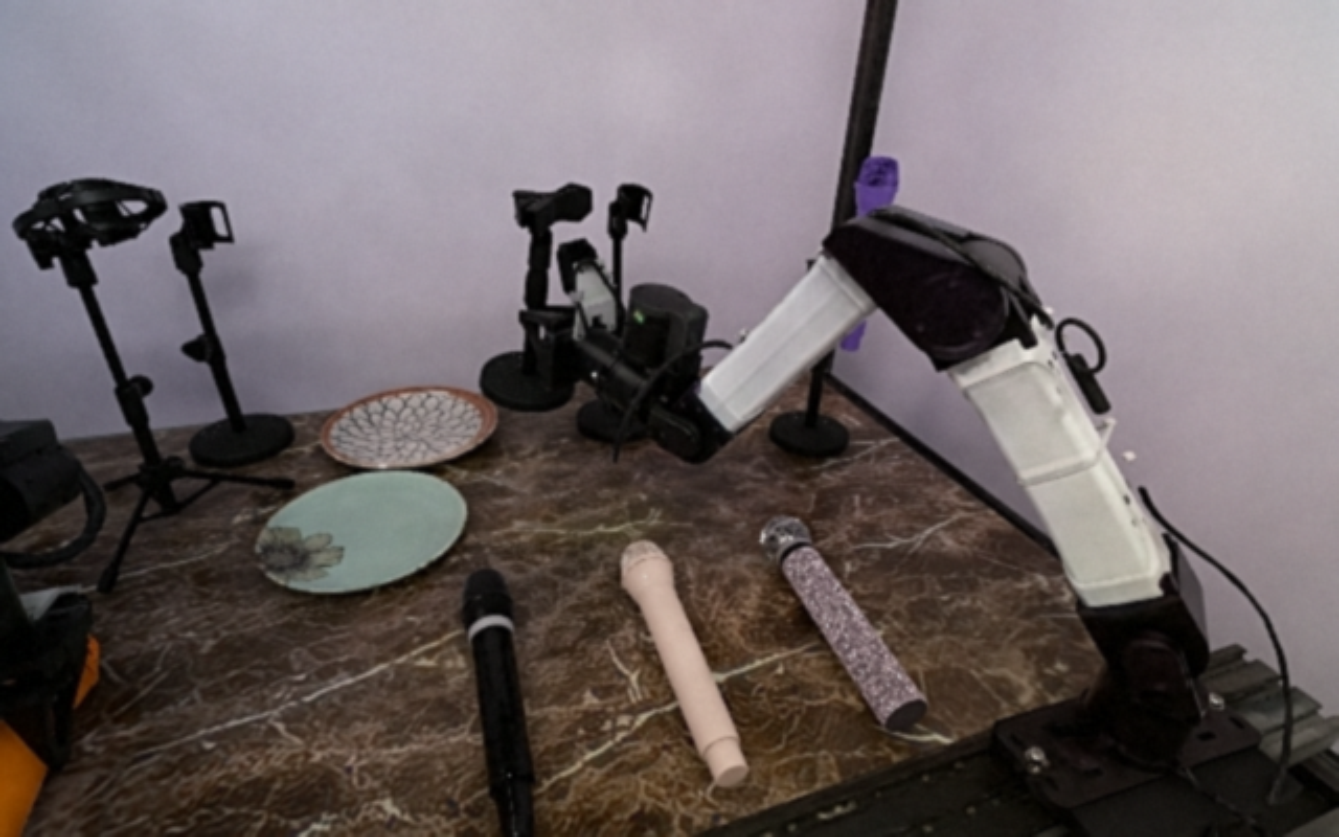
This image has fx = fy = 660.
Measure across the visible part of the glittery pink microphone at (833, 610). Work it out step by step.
Actual size: about 22.2 cm
Edge pixels: (771, 521), (913, 726)
Size in pixels = sqrt((913 - 771)^2 + (726 - 521)^2) = 249 px
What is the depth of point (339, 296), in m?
0.900
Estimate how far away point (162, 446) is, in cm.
83.1
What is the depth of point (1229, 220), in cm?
57.8
